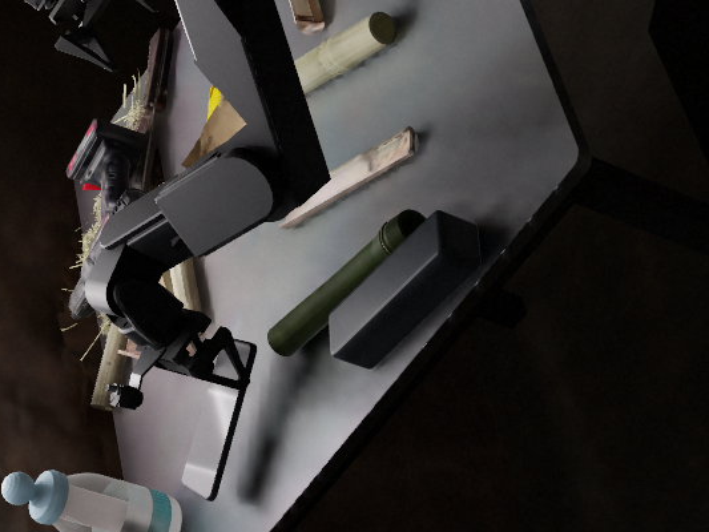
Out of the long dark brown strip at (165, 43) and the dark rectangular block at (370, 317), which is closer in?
dark rectangular block
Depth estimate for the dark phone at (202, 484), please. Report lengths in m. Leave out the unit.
2.85
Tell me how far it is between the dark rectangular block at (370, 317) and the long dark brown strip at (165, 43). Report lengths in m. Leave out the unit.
0.85
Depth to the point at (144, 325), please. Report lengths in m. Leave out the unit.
2.77
